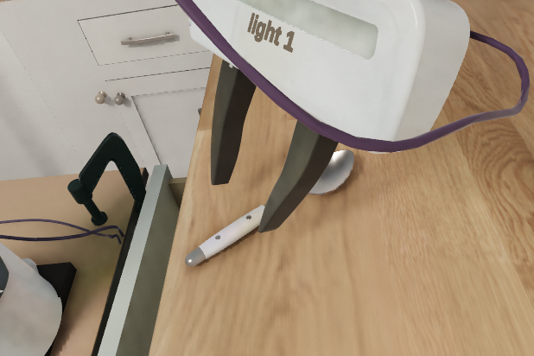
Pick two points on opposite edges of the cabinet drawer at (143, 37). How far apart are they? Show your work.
Actual span: about 11.8 cm
Edge pixels: (139, 10), (146, 58)
Span in pixels = sqrt((146 - 139)^2 + (58 - 10)^2) = 49 px
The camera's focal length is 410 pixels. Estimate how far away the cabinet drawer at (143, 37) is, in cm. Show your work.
Depth = focal length * actual span / span in pixels = 410 * 11.8 / 49 = 98.7 cm
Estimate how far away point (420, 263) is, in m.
0.29
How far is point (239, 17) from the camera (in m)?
0.27
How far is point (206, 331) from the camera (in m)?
0.29
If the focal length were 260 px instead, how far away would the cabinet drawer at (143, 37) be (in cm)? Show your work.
Depth = focal length * actual span / span in pixels = 260 * 11.8 / 49 = 62.6 cm
